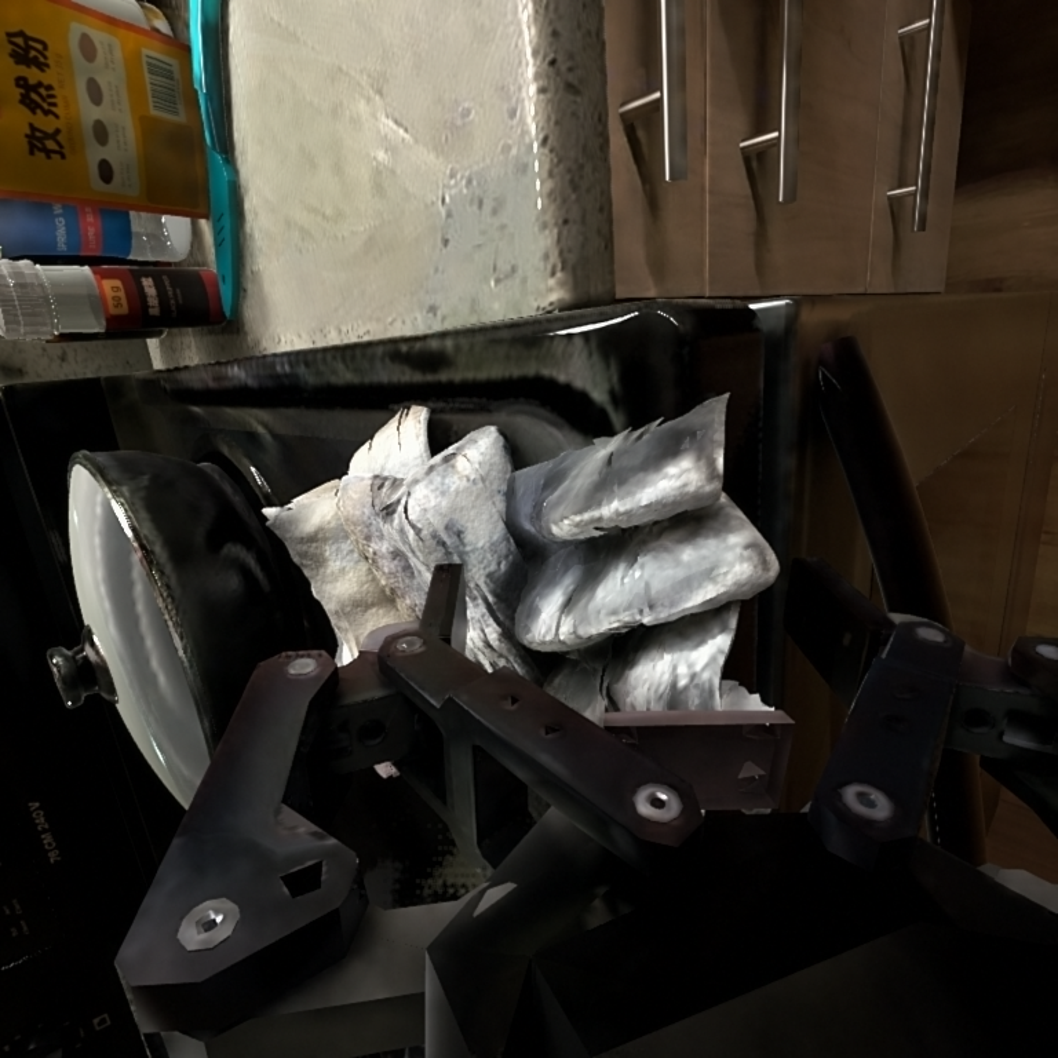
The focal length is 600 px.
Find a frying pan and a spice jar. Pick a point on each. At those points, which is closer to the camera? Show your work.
Frying pan: pixel (175, 528), depth ≈ 33.0 cm
Spice jar: pixel (131, 302), depth ≈ 41.6 cm
Comparison: 33.0 < 41.6
Closer to the camera: frying pan
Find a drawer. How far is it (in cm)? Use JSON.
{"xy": [937, 47], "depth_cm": 51.3}
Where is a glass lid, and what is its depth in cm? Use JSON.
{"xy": [126, 621], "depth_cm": 33.3}
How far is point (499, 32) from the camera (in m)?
0.22
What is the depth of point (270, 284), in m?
0.41
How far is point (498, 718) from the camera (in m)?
0.09
